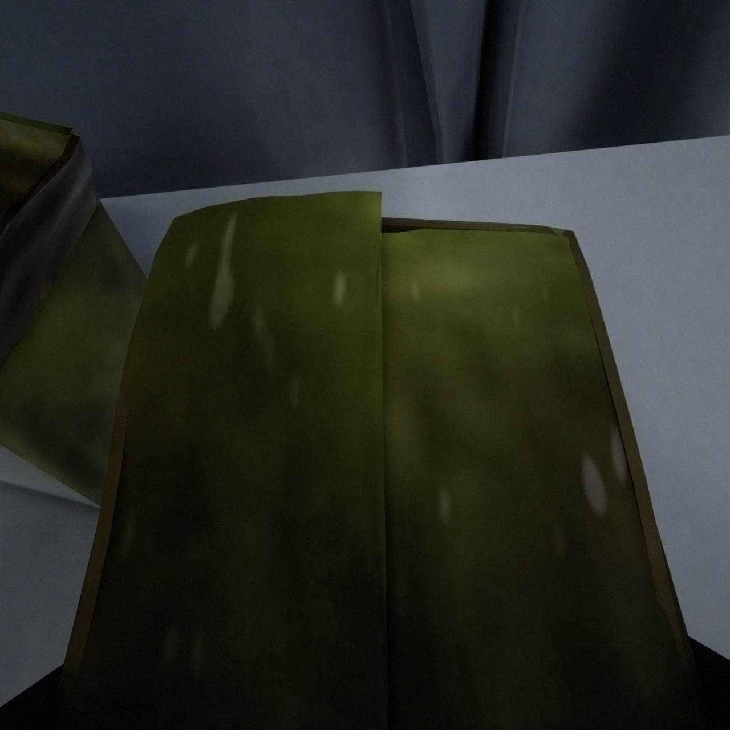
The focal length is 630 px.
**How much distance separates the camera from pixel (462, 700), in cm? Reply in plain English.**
Relative to the camera, pixel (462, 700) sits at a depth of 8.7 centimetres.

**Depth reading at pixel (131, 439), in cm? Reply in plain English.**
Pixel (131, 439) is at a depth of 10.9 centimetres.

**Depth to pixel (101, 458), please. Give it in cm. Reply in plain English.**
Looking through the camera, pixel (101, 458) is about 23.6 centimetres away.

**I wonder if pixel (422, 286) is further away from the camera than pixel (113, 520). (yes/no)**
yes

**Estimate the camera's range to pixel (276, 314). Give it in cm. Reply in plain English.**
The z-distance from the camera to pixel (276, 314) is 11.8 centimetres.

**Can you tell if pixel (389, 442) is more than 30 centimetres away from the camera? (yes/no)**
no

